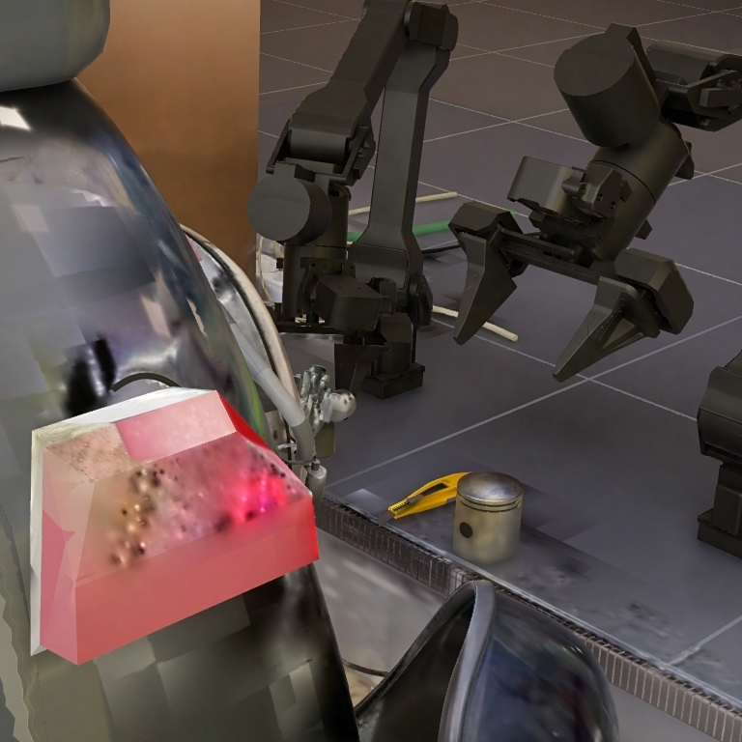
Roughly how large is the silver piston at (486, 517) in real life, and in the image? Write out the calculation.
Actual size ≈ 8.1 cm
Opposite edges: (483, 563), (491, 471)
Size in the image = √((491 − 483)² + (563 − 471)²) = 92 px
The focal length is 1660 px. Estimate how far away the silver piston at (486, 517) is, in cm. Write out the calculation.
Distance from the camera = focal length × actual size / size in the image = 1660 × 8.1 / 92 = 146.2 cm
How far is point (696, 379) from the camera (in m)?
1.86
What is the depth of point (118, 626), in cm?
82.2
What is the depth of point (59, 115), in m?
1.00
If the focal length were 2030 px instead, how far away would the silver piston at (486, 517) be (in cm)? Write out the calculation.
Distance from the camera = focal length × actual size / size in the image = 2030 × 8.1 / 92 = 178.7 cm
